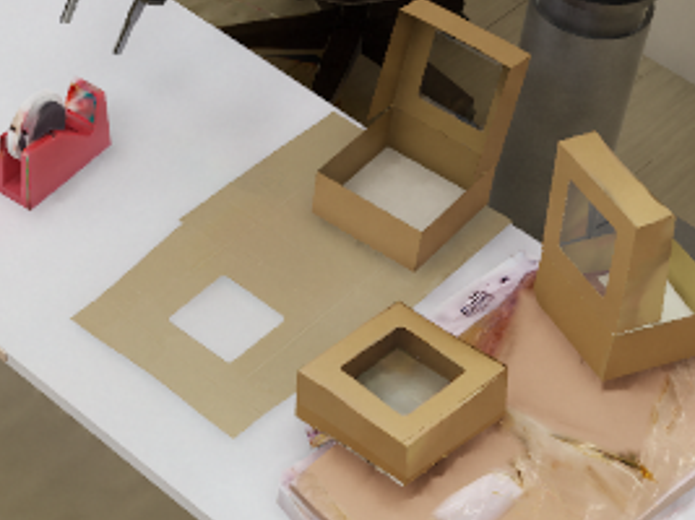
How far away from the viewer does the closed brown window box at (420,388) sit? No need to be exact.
7 feet
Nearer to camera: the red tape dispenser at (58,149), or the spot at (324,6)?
the red tape dispenser at (58,149)
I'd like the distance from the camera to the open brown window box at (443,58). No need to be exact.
8 feet
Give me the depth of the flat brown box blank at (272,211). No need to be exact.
8 feet
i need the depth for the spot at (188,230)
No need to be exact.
8 feet
